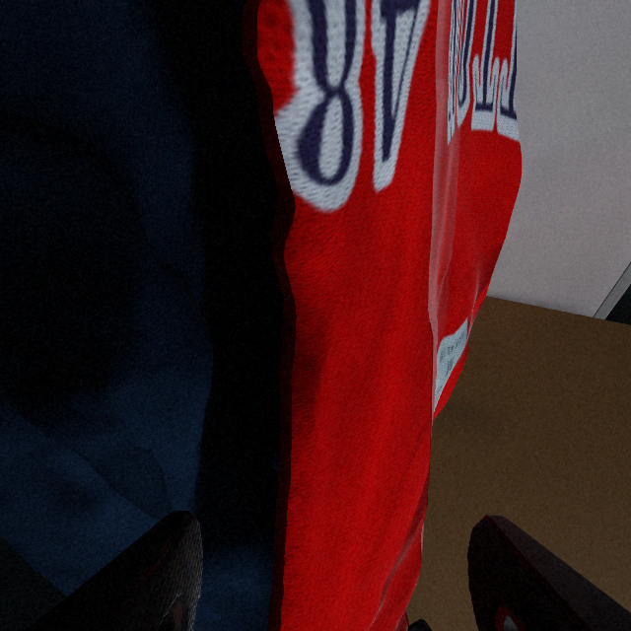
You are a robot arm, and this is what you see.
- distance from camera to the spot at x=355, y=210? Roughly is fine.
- 11 cm
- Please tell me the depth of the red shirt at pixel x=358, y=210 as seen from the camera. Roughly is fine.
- 11 cm
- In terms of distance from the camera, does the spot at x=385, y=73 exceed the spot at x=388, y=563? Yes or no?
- no
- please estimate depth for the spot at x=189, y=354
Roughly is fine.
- 13 cm
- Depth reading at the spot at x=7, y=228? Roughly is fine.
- 9 cm
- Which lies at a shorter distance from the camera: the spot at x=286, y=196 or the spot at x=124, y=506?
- the spot at x=286, y=196
